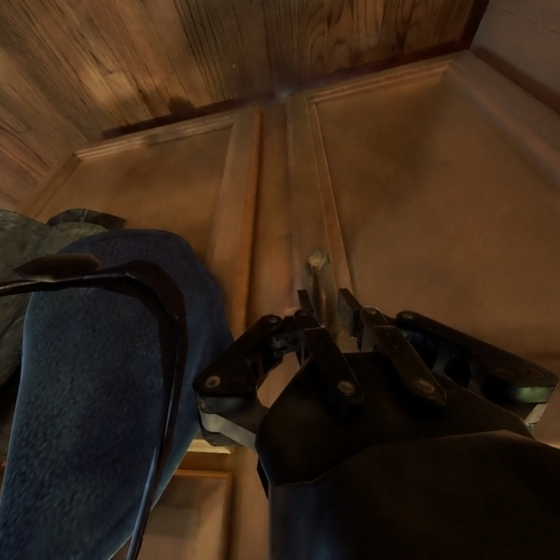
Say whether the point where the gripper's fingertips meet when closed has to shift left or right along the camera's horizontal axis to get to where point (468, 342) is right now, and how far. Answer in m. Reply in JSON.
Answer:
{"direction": "right", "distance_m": 0.051}

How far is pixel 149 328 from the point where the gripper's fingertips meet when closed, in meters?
0.147

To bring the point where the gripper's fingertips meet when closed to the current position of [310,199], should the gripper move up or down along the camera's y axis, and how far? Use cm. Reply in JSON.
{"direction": "up", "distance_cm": 11.4}

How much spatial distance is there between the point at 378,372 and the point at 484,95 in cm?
43.6

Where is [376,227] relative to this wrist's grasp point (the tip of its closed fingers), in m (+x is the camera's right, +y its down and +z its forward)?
(0.072, -0.074, 0.057)

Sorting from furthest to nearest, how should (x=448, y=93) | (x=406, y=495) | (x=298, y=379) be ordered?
(x=448, y=93)
(x=298, y=379)
(x=406, y=495)

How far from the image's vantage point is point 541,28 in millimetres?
269

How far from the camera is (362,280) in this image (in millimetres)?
199

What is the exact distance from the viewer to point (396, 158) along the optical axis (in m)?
0.272

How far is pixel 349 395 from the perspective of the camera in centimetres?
6.4

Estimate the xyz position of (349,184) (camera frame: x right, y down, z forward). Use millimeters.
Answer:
(90, -124, 266)

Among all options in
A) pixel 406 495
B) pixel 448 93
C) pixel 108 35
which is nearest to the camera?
pixel 406 495

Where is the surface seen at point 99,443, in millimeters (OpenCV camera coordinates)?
(-117, 106, 134)

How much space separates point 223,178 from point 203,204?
5.4cm

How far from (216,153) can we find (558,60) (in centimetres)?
47.4

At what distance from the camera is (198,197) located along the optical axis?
1.041ft

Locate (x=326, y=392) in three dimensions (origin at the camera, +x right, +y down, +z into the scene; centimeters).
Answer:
(1.6, 3.8, 7.0)

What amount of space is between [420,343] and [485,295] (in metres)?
0.107

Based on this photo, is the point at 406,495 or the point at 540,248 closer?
the point at 406,495

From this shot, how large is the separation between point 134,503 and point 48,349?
0.114m

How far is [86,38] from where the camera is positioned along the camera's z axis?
435mm

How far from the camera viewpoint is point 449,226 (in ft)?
0.683

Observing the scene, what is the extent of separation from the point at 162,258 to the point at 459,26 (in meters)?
0.732

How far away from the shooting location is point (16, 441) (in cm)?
12.5

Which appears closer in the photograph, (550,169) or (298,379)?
(298,379)

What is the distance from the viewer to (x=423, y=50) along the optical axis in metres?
0.454

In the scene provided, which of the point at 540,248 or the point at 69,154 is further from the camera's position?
the point at 69,154
